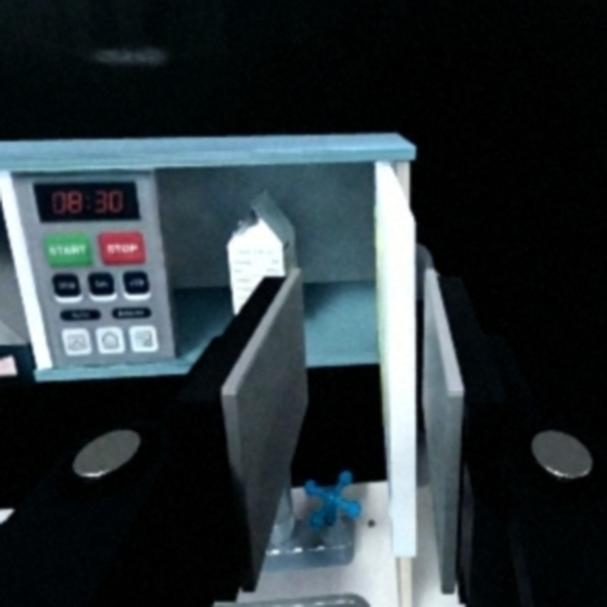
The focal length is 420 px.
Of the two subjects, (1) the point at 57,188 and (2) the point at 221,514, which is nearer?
(2) the point at 221,514

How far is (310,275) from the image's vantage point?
0.407 m

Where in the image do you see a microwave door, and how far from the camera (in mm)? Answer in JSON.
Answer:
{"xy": [406, 258], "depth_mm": 127}

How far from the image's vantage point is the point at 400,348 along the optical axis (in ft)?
0.463

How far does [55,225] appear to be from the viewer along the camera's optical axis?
0.290 m

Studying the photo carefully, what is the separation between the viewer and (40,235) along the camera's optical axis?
0.965 feet

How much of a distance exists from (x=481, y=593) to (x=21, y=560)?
4.6 centimetres

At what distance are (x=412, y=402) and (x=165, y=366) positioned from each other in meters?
0.213

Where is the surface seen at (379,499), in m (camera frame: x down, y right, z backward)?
(0.192, 0.100, -0.519)

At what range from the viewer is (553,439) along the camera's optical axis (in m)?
0.047

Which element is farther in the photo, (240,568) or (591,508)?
(240,568)

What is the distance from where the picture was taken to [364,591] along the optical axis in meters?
0.446

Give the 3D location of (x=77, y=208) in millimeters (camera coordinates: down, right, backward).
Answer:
(-67, -127, -282)

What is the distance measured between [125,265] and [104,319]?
0.132 ft

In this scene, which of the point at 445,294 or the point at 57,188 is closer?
the point at 445,294

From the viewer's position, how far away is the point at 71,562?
0.157ft

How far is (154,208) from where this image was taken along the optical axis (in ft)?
0.903
